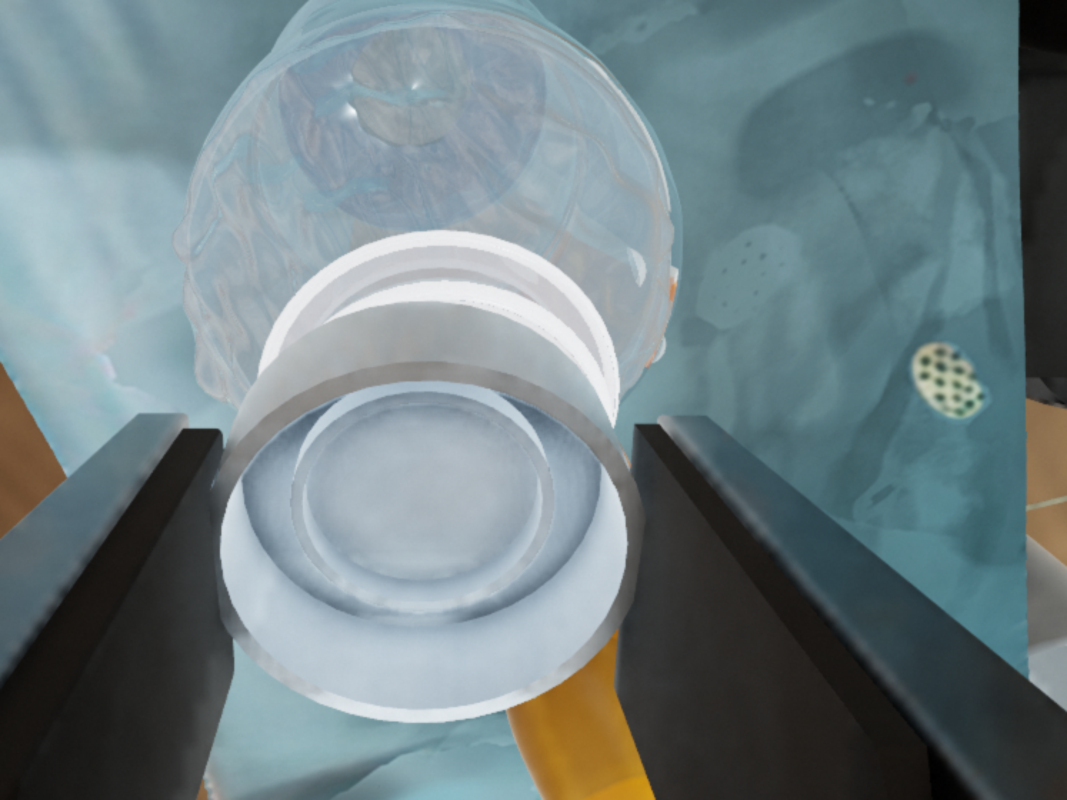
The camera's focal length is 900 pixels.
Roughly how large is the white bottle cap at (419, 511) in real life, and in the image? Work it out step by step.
Actual span ≈ 3.3 cm
Edges: (211, 534), (638, 488)
Apparent span = √((638 − 211)² + (534 − 488)²) = 429 px
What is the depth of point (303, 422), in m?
0.076
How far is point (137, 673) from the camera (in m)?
0.049
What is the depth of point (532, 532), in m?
0.078
